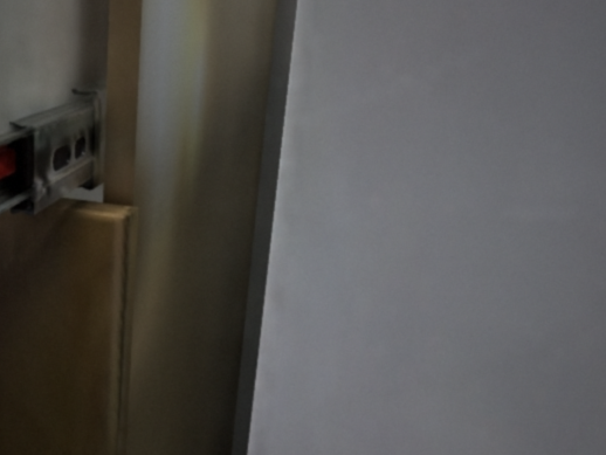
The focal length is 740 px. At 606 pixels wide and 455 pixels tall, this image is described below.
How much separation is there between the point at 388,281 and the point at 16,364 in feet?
0.893

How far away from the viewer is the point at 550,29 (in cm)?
12.2

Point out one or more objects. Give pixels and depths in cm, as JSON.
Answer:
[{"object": "drawer runner", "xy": [62, 139], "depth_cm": 29.5}]

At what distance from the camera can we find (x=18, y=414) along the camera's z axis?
0.359m

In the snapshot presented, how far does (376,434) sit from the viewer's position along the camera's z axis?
0.143m

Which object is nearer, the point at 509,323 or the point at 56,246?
the point at 509,323

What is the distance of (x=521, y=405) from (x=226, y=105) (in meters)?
0.480

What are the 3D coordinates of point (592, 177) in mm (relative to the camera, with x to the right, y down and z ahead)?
(48, -8, 128)

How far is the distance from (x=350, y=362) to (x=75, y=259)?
22.5cm

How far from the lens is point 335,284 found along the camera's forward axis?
0.445 feet

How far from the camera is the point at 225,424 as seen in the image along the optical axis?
35.90 inches

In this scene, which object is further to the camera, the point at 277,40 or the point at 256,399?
the point at 277,40

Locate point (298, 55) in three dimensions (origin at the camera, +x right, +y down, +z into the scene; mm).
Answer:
(-1, -29, 126)

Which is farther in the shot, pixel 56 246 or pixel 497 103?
pixel 56 246

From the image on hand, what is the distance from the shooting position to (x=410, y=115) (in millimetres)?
127

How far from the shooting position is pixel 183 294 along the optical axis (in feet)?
1.652

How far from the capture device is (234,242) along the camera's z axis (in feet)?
2.505

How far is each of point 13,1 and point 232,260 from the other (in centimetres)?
51.7
